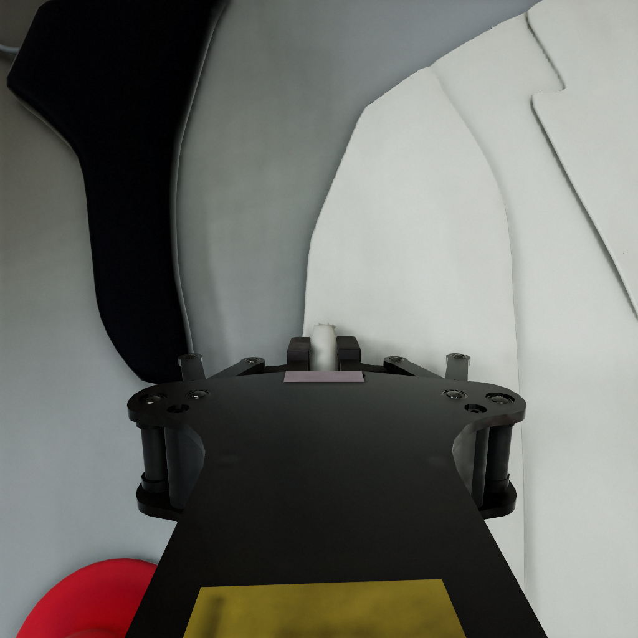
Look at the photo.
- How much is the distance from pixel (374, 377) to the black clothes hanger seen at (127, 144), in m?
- Around 0.157 meters, point to point.
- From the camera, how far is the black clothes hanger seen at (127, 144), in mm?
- 198 millimeters, roughly.
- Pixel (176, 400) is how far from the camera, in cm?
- 10.2 centimeters from the camera.
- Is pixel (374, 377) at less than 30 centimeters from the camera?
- yes
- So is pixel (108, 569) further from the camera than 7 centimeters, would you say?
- yes
